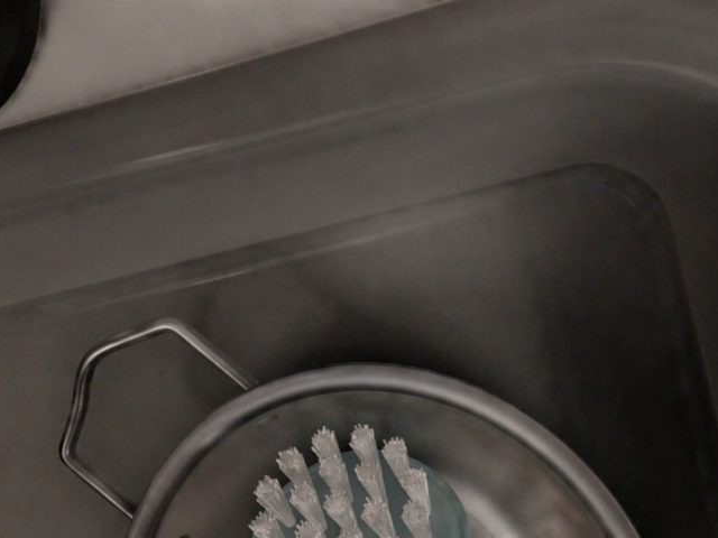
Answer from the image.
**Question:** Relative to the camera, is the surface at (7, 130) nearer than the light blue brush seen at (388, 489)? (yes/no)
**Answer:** Yes.

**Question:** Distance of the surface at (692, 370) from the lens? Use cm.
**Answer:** 15.6 cm.

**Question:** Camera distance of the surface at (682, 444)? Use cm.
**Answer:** 15.8 cm.

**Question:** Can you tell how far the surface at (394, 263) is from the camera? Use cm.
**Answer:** 17.4 cm.

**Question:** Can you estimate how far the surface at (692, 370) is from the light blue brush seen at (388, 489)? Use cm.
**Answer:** 6.0 cm.

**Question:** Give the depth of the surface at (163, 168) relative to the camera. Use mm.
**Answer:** 113 mm.

